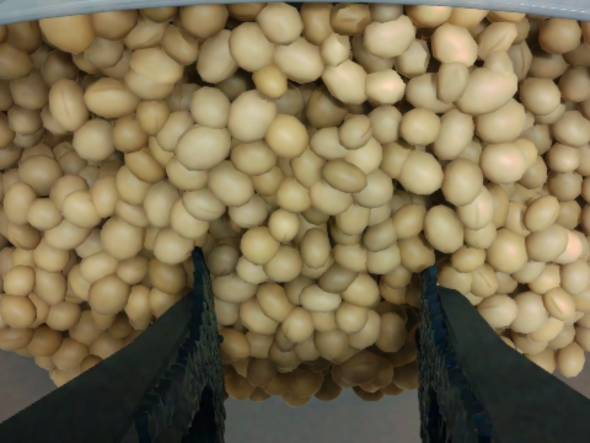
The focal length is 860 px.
Q1. The spot at pixel (325, 79): less than 0.3 m from camera? (yes/no)
A1. Yes

Q2. does the spot at pixel (98, 410) sit closer to the lens than the spot at pixel (354, 188) does
(yes/no)
A2. Yes

Q3. What is the distance between the camera and the spot at pixel (283, 140)? Use meters. Roughly is fine. Just the number.
A3. 0.14

Q4. What distance is the spot at pixel (23, 84) from the camera at? Use meters. Roughly is fine. Just the number.
A4. 0.15

Q5. Depth estimate for the spot at pixel (230, 96), please. Use meters. Roughly is fine. Just the number.
A5. 0.15

Q6. Give the 3D distance separating the spot at pixel (325, 79) and the spot at pixel (354, 188). Use meters. Roughly is fine. Just the number.
A6. 0.02

Q7. Estimate how far from the lens the spot at pixel (112, 186) is. Use meters. Roughly is fine. Just the number.
A7. 0.16

